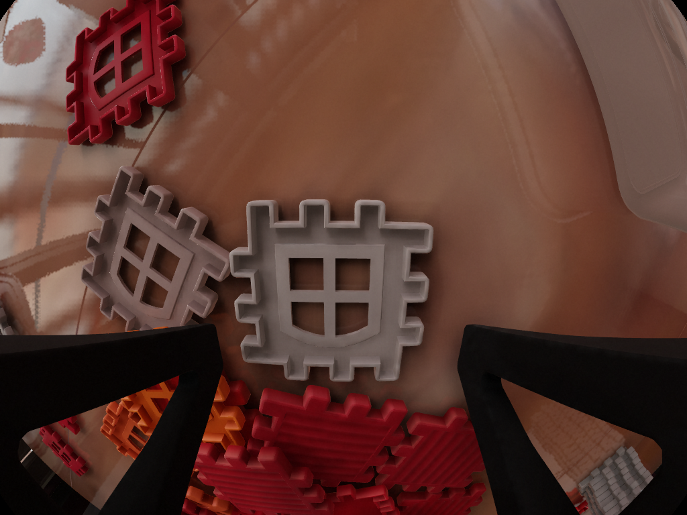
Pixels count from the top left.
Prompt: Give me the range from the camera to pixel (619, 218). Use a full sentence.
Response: Pixel (619, 218) is at a depth of 3.0 inches.

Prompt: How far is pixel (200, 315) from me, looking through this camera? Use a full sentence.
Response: In this image, the depth of pixel (200, 315) is roughly 3.1 inches.

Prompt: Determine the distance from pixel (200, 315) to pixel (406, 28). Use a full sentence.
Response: In the real scene, pixel (200, 315) and pixel (406, 28) are separated by 4.1 inches, point to point.

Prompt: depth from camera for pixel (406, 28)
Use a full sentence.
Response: Looking through the camera, pixel (406, 28) is about 2.5 inches away.

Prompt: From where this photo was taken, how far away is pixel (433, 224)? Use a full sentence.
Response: Seen from the camera, pixel (433, 224) lies at a depth of 3.1 inches.

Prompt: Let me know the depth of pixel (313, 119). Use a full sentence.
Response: In this image, the depth of pixel (313, 119) is roughly 2.8 inches.

